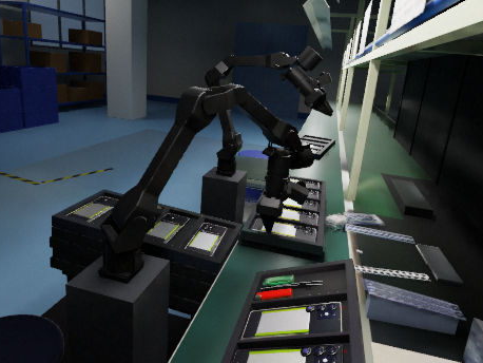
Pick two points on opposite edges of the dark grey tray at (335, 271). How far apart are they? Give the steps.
Physical size ≈ 21.0 cm
Edge pixels: (241, 310), (359, 310)
Size in pixels = 359 - 241 = 118 px
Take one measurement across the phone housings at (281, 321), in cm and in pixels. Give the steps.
Physical size ≈ 16.7 cm
Edge pixels: (245, 324), (342, 316)
Size in pixels = √((342 - 245)² + (324 - 316)²) = 97 px
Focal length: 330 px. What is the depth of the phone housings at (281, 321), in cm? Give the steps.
Distance from the camera = focal length × physical size / size in pixels = 330 × 16.7 / 97 = 56.8 cm
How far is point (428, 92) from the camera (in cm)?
189.9
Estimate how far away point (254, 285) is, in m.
0.686
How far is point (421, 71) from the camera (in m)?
2.128
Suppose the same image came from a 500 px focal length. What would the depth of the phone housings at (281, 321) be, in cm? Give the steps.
Distance from the camera = focal length × physical size / size in pixels = 500 × 16.7 / 97 = 86.1 cm
